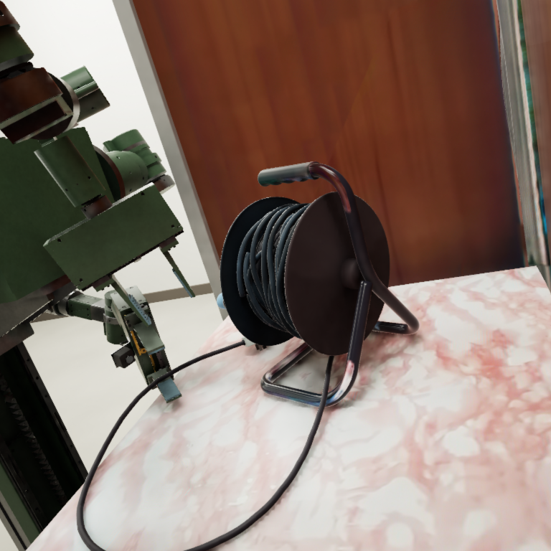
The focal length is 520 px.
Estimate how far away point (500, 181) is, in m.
1.027
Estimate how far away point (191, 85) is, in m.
1.048
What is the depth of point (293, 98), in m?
1.027
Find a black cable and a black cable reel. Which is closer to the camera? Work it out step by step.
Black cable: pixel (79, 517), depth ≈ 59.5 cm
Black cable reel: pixel (333, 313), depth ≈ 70.2 cm
Comparison: 59.5 < 70.2
Closer to the camera: black cable
